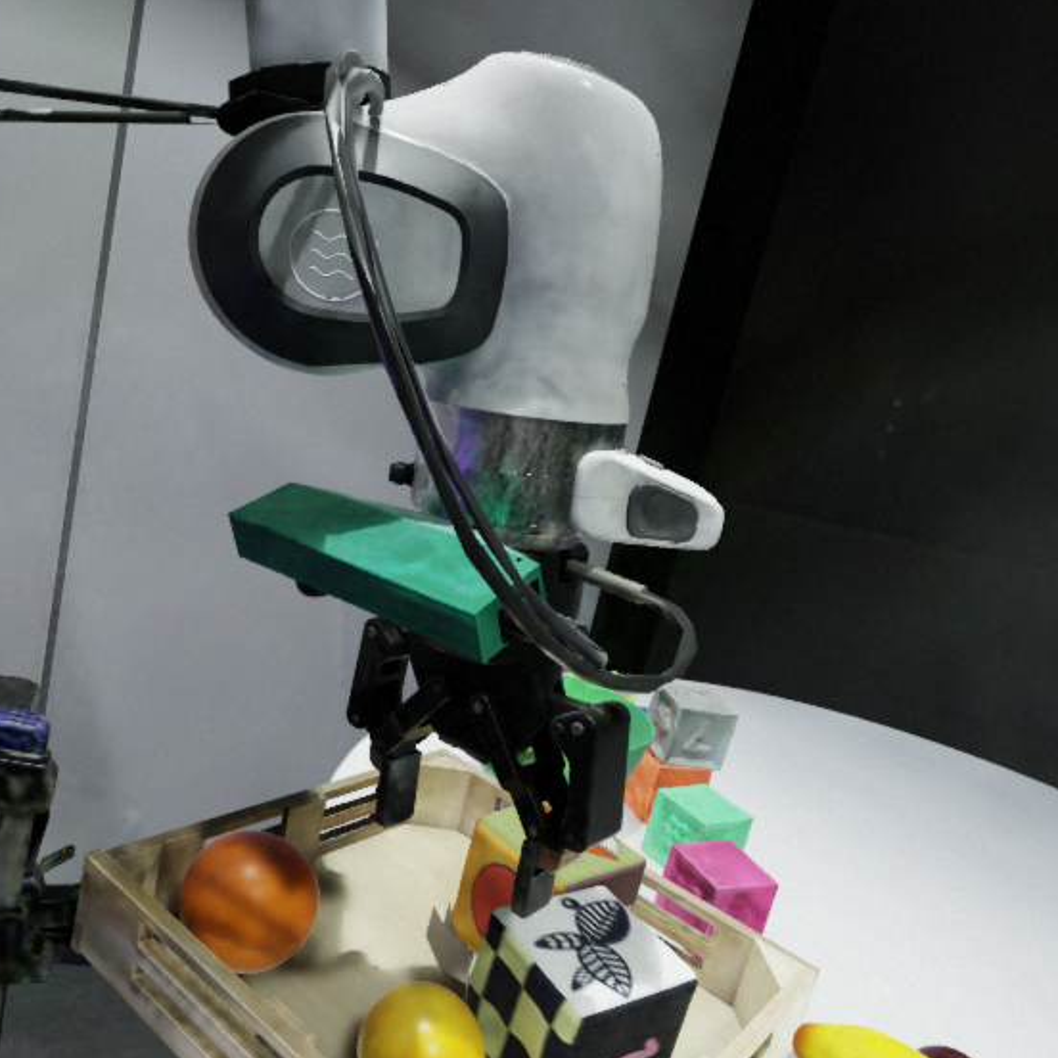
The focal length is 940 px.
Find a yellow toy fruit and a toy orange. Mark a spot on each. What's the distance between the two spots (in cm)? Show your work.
Yellow toy fruit: at (399, 1045), depth: about 41.8 cm
Toy orange: at (255, 874), depth: about 48.3 cm
Gap in the image plane: about 9.7 cm
Depth gap = 48.3 - 41.8 = 6.5 cm
Distance = sqrt(gap in the image plane^2 + depth gap^2) = sqrt(9.7^2 + 6.5^2) = 11.7 cm
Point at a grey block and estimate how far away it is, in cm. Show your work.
Position in the image: (696, 735)
Edge pixels: (685, 766), (696, 686)
Size in pixels = sqrt((696 - 685)^2 + (766 - 686)^2) = 81 px
Real size: about 7.1 cm
Distance from the camera = focal length * real size / size in pixels = 940 * 7.1 / 81 = 82.4 cm
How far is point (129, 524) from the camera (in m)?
1.448
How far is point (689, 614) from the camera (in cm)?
191.1
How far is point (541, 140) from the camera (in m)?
0.340
